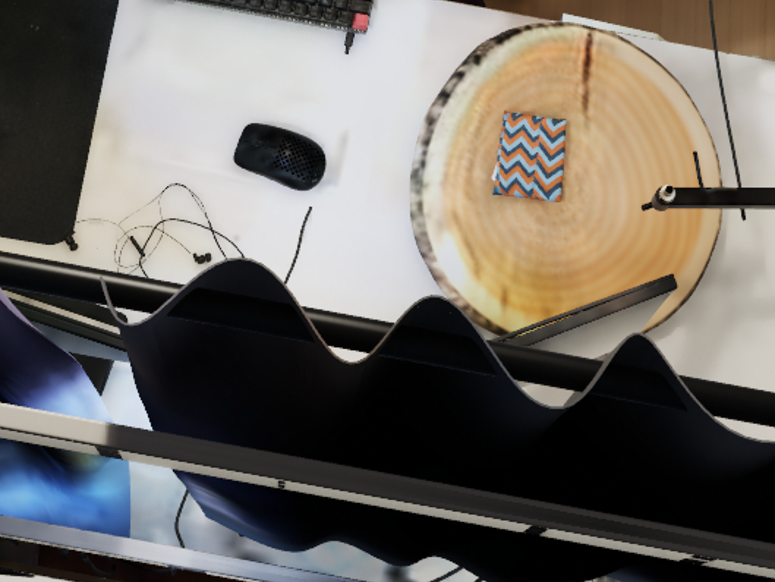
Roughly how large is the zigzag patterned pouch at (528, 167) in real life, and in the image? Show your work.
True size ≈ 10.0 cm
Opposite edges: (525, 197), (535, 115)
Apparent size = sqrt((535 - 525)^2 + (197 - 115)^2) = 83 px
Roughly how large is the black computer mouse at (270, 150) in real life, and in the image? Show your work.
True size ≈ 11.4 cm
Opposite edges: (239, 138), (324, 172)
Apparent size = sqrt((324 - 239)^2 + (172 - 138)^2) = 92 px
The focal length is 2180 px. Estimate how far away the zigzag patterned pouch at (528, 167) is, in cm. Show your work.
Distance = focal length * true size / apparent size = 2180 * 10.0 / 83 = 262.7 cm
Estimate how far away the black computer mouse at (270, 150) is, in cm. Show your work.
Distance = focal length * true size / apparent size = 2180 * 11.4 / 92 = 270.1 cm
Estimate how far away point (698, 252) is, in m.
2.635
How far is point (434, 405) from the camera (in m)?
1.325
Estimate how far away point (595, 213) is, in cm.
263.2
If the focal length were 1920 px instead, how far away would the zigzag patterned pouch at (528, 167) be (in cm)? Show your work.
Distance = focal length * true size / apparent size = 1920 * 10.0 / 83 = 231.3 cm
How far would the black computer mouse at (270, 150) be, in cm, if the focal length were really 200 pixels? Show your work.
Distance = focal length * true size / apparent size = 200 * 11.4 / 92 = 24.8 cm
